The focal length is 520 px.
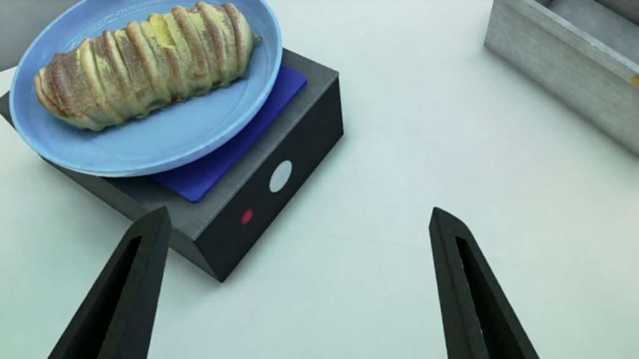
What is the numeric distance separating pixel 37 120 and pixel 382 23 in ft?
1.068

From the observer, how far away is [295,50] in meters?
0.514

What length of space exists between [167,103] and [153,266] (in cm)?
26.0

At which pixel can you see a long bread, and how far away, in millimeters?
(176, 62), 357 millimeters

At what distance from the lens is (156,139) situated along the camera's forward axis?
35.8 centimetres

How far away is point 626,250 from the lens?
0.372 meters

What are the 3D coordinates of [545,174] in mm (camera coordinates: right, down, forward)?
(178, -4, 412)

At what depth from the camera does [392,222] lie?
40.2 cm

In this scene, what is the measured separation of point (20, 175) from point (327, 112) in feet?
0.922

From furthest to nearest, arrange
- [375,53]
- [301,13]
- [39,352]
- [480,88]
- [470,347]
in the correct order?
[301,13], [375,53], [480,88], [39,352], [470,347]

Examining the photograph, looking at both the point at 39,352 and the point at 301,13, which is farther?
the point at 301,13

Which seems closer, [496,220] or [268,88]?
[268,88]

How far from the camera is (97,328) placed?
115 millimetres

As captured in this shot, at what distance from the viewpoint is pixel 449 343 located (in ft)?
0.392

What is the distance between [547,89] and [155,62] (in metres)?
0.326

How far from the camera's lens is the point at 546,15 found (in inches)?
15.96

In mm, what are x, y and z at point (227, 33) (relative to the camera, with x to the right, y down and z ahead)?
(-65, -102, 366)

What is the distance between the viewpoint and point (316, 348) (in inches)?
14.01
